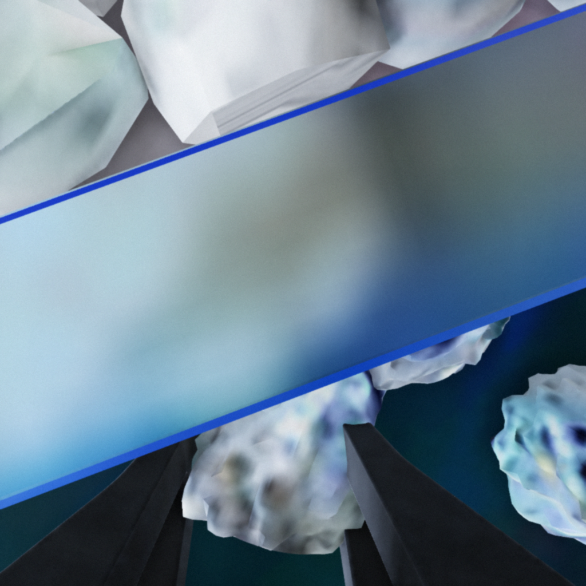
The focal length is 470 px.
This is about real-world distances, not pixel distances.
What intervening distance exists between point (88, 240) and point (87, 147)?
0.031 metres

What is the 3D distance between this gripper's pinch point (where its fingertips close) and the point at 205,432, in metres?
0.016

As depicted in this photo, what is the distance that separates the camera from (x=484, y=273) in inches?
1.71

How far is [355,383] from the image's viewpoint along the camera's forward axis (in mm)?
94

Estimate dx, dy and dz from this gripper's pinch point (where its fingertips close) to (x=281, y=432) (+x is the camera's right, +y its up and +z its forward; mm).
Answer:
(5, 3, -24)

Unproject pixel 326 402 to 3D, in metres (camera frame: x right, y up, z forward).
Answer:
(0.007, -0.022, 0.093)

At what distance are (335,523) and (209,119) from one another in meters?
0.079

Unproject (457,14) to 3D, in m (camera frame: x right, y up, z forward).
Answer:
(0.023, 0.039, 0.066)

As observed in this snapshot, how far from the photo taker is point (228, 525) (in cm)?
9.0

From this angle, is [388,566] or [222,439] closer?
[388,566]

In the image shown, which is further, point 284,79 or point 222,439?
point 222,439

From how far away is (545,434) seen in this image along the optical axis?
105 millimetres

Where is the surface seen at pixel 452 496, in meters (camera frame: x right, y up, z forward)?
(0.023, -0.029, 0.067)

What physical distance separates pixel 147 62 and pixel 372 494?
7.3 cm

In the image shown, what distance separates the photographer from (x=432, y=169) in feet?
0.140

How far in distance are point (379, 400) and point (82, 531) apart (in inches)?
2.31

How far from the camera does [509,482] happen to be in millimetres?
120

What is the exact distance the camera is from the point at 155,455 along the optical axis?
8.5cm

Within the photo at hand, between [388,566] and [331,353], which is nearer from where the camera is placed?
[331,353]

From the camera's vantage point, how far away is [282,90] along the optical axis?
66 mm

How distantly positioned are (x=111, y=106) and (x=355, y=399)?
0.219ft

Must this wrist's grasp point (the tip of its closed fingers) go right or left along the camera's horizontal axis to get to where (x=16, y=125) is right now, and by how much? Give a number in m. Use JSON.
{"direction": "left", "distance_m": 0.027}

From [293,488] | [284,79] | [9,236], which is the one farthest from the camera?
[293,488]

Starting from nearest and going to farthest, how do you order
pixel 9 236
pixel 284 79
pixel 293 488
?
pixel 9 236, pixel 284 79, pixel 293 488

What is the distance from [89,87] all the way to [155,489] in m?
0.061

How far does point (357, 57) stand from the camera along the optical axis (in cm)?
6.5
